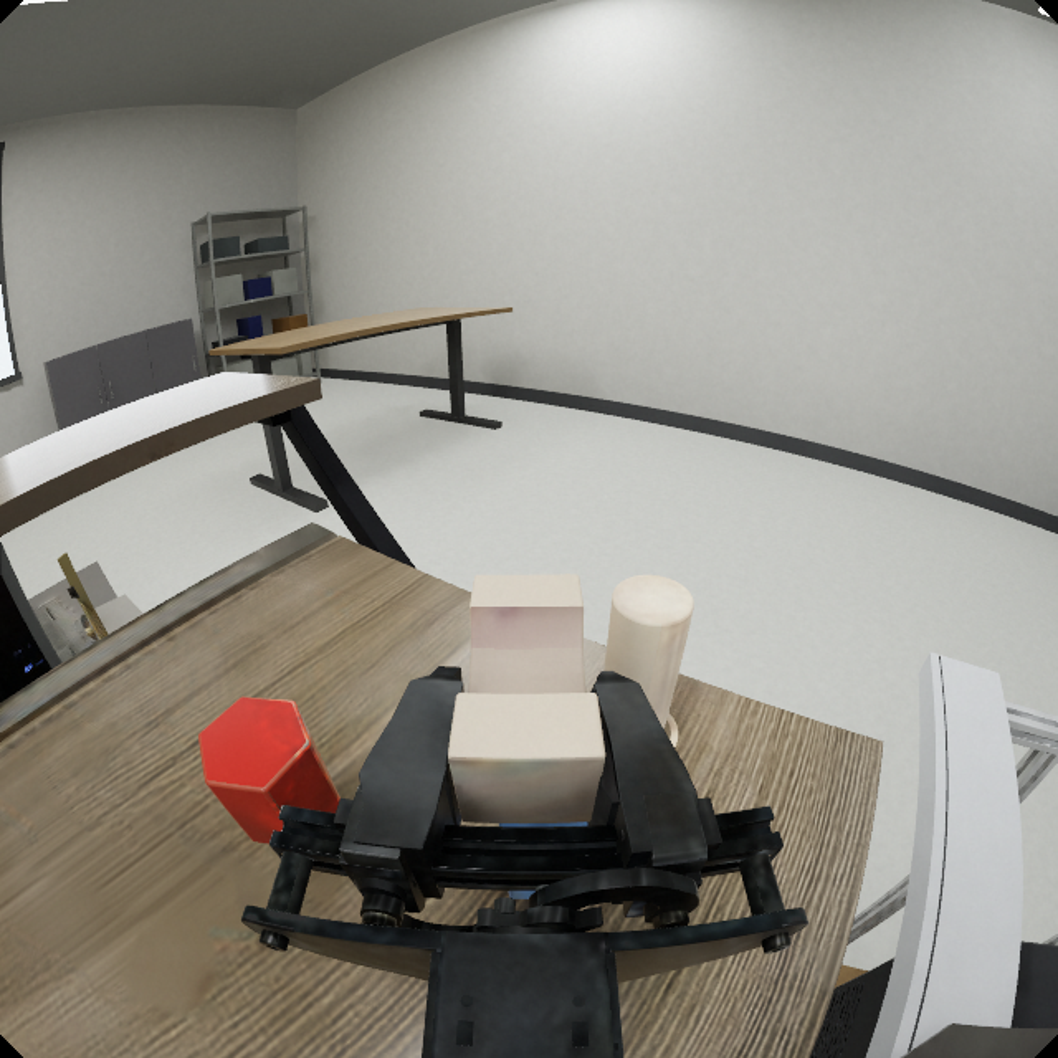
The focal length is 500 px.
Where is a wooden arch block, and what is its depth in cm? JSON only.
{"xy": [500, 746], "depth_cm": 8.7}
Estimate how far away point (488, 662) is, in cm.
12.5
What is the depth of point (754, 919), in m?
0.06
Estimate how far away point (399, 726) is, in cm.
9.8
